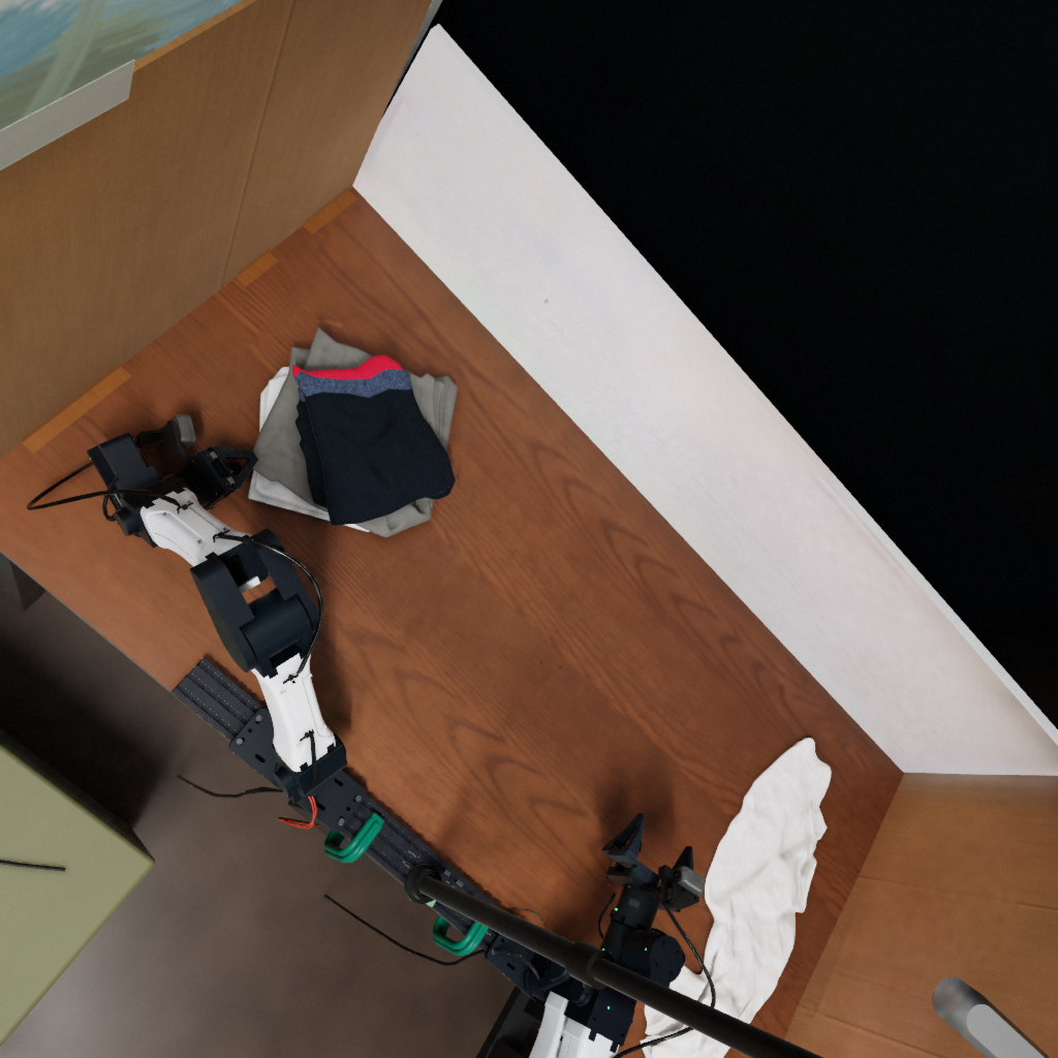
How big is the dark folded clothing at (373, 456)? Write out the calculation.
Actual span ≈ 22.4 cm
Edges: (349, 368), (390, 513)
Apparent span = √((390 - 349)² + (513 - 368)²) = 151 px
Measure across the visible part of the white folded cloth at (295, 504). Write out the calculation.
Actual span ≈ 12.5 cm
Edges: (250, 483), (327, 520)
Apparent span = √((327 - 250)² + (520 - 483)²) = 85 px
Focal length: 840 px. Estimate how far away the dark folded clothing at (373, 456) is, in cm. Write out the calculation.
Distance = focal length × actual span / apparent span = 840 × 22.4 / 151 = 124.6 cm
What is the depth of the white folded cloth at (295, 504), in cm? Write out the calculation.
Distance = focal length × actual span / apparent span = 840 × 12.5 / 85 = 123.5 cm
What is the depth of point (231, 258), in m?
1.23
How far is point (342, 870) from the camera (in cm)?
191.5
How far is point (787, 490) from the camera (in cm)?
138.4
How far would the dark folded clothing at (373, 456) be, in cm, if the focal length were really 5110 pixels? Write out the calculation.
Distance = focal length × actual span / apparent span = 5110 × 22.4 / 151 = 758.0 cm
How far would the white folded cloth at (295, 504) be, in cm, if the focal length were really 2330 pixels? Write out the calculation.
Distance = focal length × actual span / apparent span = 2330 × 12.5 / 85 = 342.6 cm
